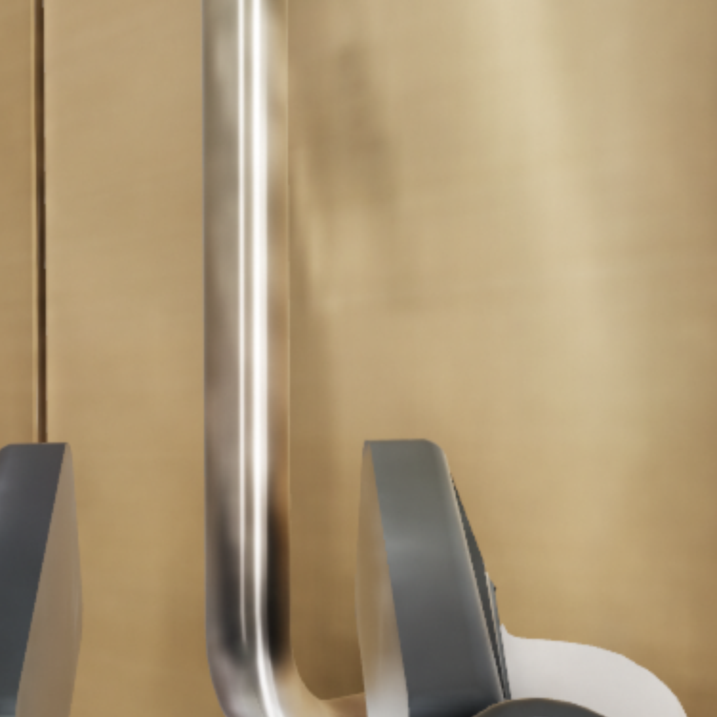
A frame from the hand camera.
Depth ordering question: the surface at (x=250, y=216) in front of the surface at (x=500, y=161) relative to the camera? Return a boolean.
true
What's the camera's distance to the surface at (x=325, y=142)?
16.2 cm
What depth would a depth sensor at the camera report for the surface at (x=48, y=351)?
19.8 cm
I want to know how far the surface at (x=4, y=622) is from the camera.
9.3 cm
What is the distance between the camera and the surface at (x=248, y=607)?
12.2 cm
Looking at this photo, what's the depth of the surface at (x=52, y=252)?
19.8 cm
